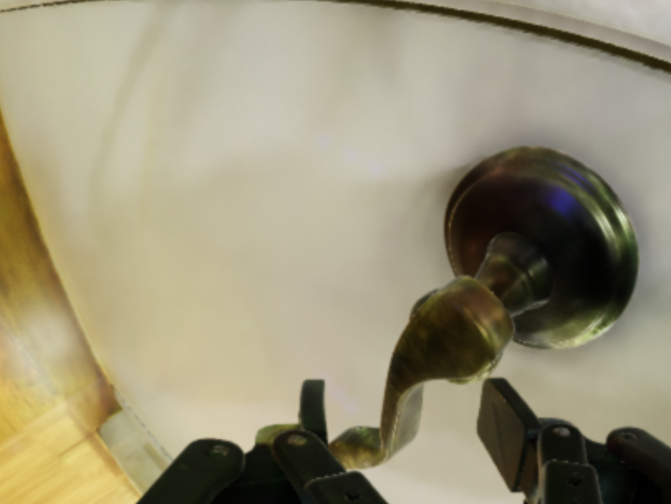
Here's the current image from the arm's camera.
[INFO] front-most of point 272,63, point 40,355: point 272,63
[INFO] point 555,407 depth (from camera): 0.17 m
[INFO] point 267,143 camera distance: 0.23 m
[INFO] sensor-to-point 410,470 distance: 0.27 m
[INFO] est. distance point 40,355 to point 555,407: 1.13 m
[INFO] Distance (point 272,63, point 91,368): 1.14 m
